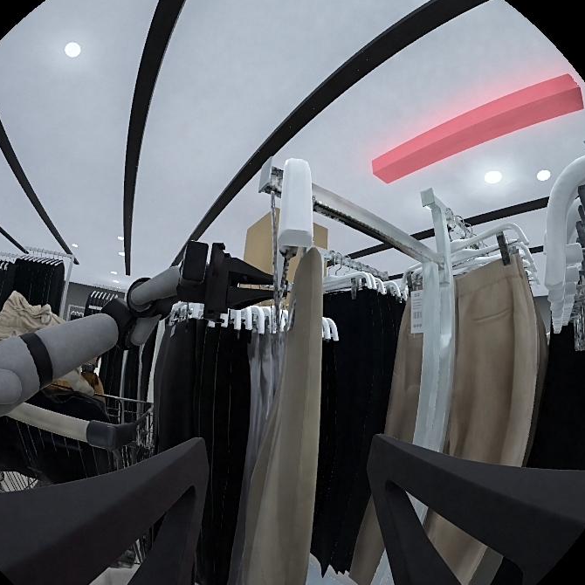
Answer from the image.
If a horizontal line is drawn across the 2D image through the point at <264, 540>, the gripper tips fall above it.
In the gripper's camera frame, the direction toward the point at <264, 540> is down.
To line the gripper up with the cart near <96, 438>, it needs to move 21.3 cm to the left.
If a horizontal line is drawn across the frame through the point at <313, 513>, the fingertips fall above it.
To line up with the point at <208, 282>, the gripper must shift left.
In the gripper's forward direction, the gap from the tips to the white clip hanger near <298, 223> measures 1.6 cm.
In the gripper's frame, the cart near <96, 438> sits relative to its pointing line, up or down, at 13.1 cm down.
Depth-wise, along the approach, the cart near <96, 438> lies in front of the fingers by 14.7 cm.
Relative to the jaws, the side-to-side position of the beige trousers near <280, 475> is 0.2 cm to the left.
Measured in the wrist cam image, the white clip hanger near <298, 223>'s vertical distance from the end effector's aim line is 6.8 cm up.
